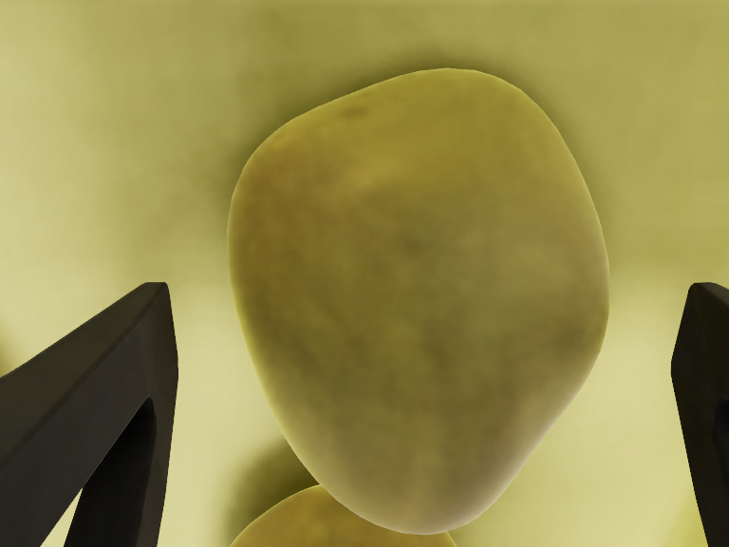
Prompt: distance from camera to the spot at [315, 77]?
Response: 5.1 inches

Prompt: camera to the spot at [55, 348] distance pls
Response: 3.6 inches

Prompt: Find the real distance, not the image one, between the spot at [315, 77] and the spot at [55, 348].
Response: 2.2 inches

Prompt: what is distance of the spot at [262, 311] to the camera
Response: 4.3 inches

